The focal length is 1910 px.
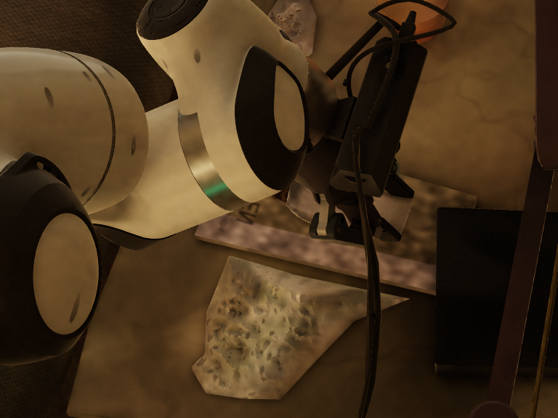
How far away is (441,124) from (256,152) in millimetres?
443

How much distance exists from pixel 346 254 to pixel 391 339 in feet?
0.297

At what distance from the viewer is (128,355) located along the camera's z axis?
1746 millimetres

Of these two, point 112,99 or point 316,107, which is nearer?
point 112,99

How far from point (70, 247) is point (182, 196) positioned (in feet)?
1.249

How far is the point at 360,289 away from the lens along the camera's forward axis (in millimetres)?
1748

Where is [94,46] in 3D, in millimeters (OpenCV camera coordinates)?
(-172, -151, 1771)

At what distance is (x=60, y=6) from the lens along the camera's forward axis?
1.773 m

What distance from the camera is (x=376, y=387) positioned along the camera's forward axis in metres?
1.709

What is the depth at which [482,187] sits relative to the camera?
70.06 inches

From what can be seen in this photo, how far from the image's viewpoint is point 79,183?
1183mm

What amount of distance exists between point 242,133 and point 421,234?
0.397m

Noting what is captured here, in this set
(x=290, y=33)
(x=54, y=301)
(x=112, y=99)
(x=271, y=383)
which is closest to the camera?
(x=54, y=301)

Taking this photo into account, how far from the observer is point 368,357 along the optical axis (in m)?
1.442

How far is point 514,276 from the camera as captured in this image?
132.4cm

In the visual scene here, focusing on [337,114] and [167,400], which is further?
[167,400]

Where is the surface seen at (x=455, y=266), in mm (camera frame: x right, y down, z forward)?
(159, 52, 1719)
